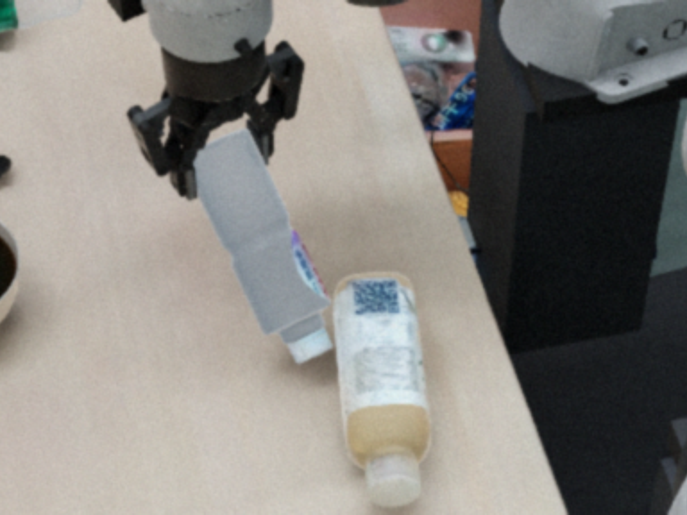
Check if the blue-grey bottle located at (253, 249) is closer to camera than the point at (532, 304).
=> Yes
At what distance from the camera does the point at (360, 342) appear, in meters?
=> Around 1.63 m.
Relative to the camera, is the point at (172, 455) farther off than the point at (501, 13)?
=> No
Depth reading at the point at (389, 499), in meters?
=> I'd estimate 1.59 m.
